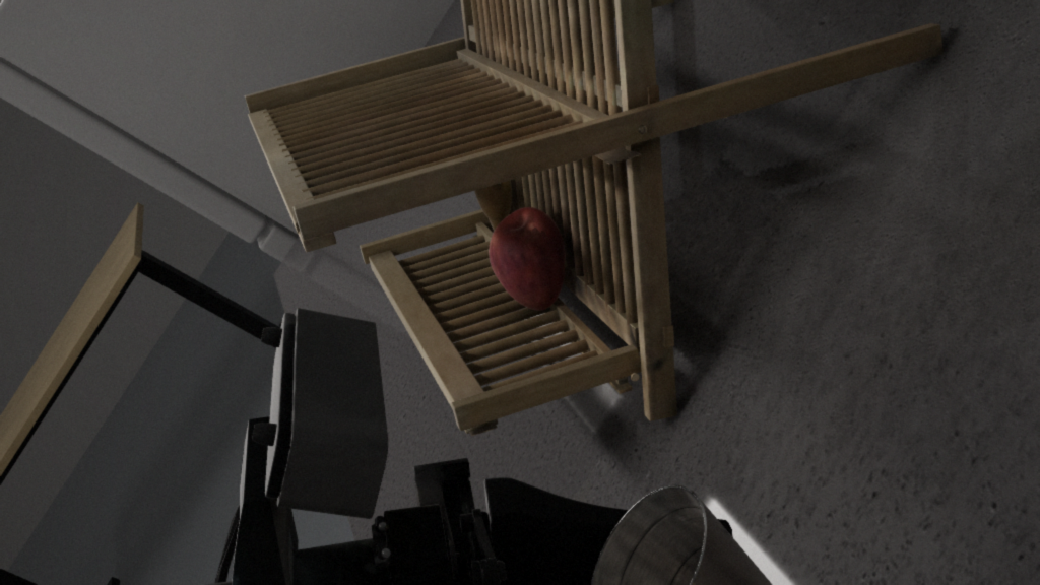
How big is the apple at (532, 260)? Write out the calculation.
True span ≈ 6.9 cm
Opposite edges: (504, 218), (557, 297)
Span in the image = √((557 − 504)² + (297 − 218)²) = 95 px
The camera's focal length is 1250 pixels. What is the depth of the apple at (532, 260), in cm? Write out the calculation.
Distance = focal length × true span / span in the image = 1250 × 6.9 / 95 = 90.8 cm
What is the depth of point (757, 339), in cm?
76.1
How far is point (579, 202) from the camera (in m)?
0.849
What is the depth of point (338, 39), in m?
1.843
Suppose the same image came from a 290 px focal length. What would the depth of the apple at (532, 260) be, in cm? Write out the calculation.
Distance = focal length × true span / span in the image = 290 × 6.9 / 95 = 21.1 cm
